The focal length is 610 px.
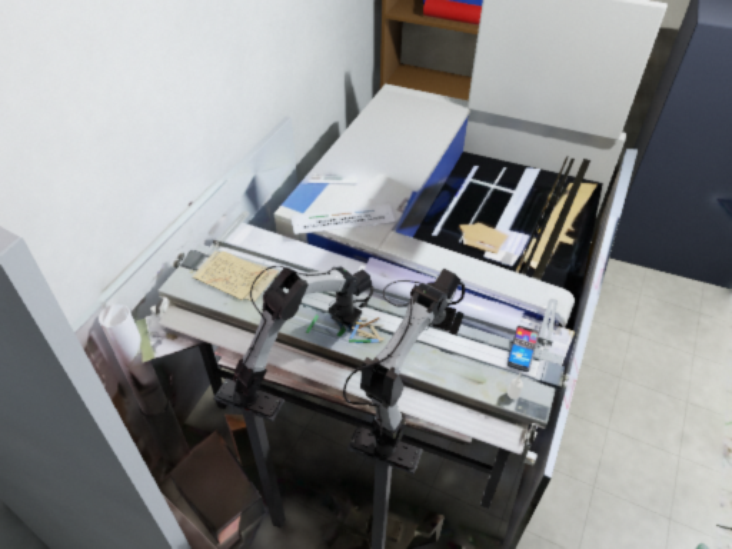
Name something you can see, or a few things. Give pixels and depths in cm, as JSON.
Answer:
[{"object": "white paper roll", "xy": [125, 352], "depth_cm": 218.1}]

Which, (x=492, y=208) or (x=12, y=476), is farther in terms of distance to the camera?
(x=492, y=208)

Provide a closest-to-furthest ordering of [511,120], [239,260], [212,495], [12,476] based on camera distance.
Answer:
[12,476], [239,260], [212,495], [511,120]

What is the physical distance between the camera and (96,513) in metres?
1.600

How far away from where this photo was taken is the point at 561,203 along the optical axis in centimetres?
309.3

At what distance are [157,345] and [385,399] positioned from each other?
1083 millimetres

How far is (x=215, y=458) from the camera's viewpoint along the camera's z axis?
2660 millimetres

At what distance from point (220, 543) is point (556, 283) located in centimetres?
182.6

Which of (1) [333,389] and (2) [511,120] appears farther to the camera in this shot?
(2) [511,120]

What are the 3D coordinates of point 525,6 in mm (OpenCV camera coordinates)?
(725, -1220, 2758)

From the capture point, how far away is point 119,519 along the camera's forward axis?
154.7 centimetres

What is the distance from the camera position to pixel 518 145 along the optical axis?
3.277 meters

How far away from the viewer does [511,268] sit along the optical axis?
2.790 m

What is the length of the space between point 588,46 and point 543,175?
2.363 ft

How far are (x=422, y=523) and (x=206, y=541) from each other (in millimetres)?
868

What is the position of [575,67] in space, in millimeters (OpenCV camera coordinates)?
(989, -975, 2860)

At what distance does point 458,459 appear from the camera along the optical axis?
8.219ft

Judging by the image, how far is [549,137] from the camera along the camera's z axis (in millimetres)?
3179
